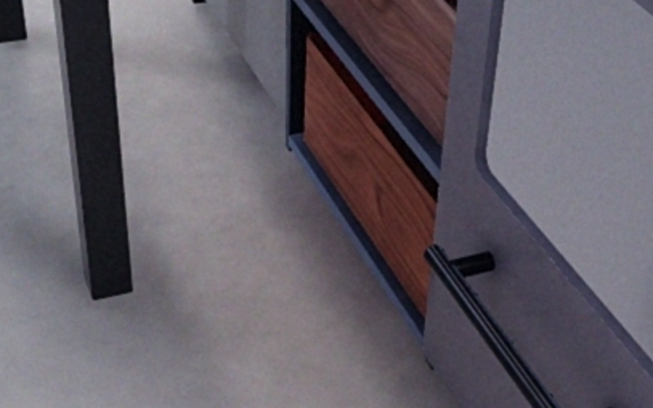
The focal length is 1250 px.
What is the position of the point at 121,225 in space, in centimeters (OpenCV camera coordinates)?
(-16.7, 1.8, 103.0)

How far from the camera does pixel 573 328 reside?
29.33 inches

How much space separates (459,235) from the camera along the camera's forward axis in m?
0.876

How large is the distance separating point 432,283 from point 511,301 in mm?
130

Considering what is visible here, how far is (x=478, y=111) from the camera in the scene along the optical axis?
0.809m

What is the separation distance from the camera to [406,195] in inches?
39.58

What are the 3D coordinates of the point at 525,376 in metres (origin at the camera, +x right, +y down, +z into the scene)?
(0.118, 0.102, 0.738)

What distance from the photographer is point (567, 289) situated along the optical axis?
74.3 cm

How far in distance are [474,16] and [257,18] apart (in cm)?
51.2

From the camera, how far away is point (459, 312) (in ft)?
2.964

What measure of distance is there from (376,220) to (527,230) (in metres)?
0.317

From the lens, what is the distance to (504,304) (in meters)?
0.829

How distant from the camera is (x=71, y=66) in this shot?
3.057 ft

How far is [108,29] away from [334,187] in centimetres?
31.9

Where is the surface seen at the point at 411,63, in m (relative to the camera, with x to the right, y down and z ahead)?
(0.065, -0.107, 0.953)

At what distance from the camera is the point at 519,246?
79.2 cm

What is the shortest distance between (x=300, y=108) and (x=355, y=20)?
200 mm
